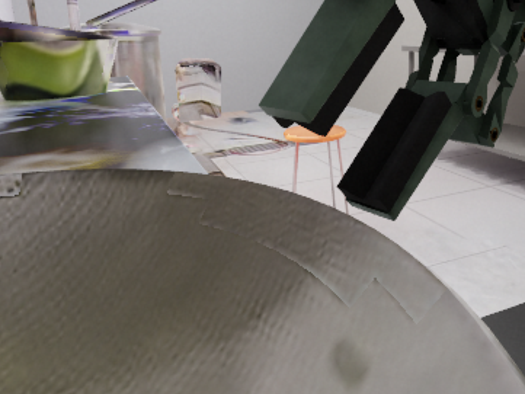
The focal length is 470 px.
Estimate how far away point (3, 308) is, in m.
0.153
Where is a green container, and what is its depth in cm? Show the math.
Position in the image: (41, 67)
Edges: (47, 40), (49, 98)
Size in pixels = sqrt((49 - 47)^2 + (98 - 40)^2) = 58 px
Actual size: about 10.5 cm
Distance from the camera = focal length * actual size / size in pixels = 470 * 10.5 / 58 = 85.1 cm
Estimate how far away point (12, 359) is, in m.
0.141
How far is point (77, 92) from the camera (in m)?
0.869
